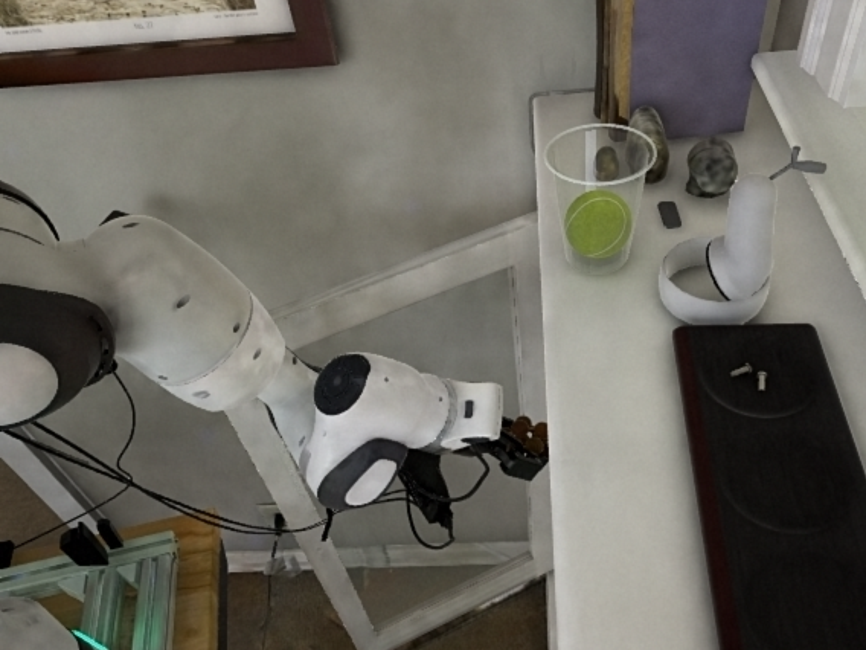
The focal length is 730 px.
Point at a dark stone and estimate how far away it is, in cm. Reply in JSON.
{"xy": [708, 165], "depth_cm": 70.7}
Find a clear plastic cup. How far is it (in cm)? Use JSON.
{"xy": [595, 153], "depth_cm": 66.2}
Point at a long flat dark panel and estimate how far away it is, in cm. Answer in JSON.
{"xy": [784, 487], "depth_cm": 50.9}
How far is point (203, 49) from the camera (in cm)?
86.5
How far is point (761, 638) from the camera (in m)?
0.434
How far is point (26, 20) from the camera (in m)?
0.850
